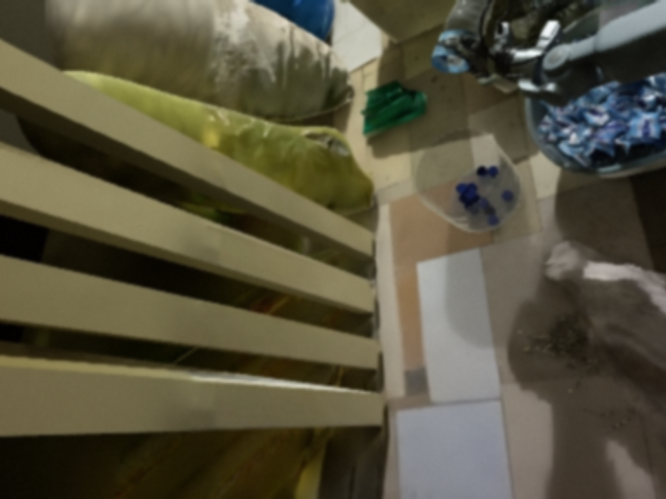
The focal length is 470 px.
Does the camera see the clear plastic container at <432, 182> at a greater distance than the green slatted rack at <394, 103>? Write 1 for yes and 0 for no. 0
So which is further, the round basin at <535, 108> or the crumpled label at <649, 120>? the round basin
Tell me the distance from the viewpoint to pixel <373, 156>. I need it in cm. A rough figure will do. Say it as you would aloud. one hundred sixty-three centimetres
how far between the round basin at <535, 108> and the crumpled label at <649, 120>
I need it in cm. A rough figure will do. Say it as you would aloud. twenty-eight centimetres
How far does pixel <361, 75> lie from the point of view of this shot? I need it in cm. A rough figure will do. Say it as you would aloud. one hundred seventy-eight centimetres
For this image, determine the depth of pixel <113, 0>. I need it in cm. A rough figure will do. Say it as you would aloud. one hundred twenty-one centimetres
